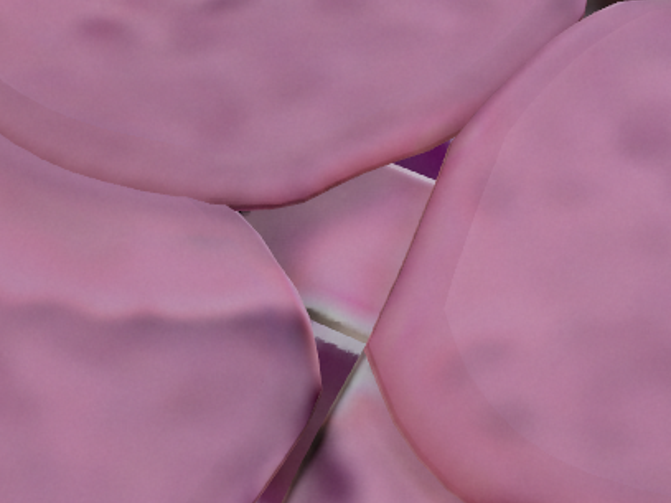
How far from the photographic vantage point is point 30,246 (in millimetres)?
194

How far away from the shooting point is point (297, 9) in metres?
0.21

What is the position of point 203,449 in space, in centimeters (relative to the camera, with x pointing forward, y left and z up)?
(17.8, 1.1, -1.7)

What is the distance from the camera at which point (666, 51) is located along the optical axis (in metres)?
0.20

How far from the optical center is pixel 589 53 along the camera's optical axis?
205 mm

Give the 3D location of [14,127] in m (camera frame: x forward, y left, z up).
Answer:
(0.204, 0.032, 0.013)

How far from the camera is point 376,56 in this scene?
0.21m

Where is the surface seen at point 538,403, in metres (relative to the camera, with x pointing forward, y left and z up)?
(0.180, -0.018, -0.014)

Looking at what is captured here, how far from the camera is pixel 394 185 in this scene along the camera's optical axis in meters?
0.21

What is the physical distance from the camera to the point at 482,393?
0.18 meters

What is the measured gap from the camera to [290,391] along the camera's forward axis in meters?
0.18

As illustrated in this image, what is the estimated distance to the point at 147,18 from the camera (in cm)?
21.5
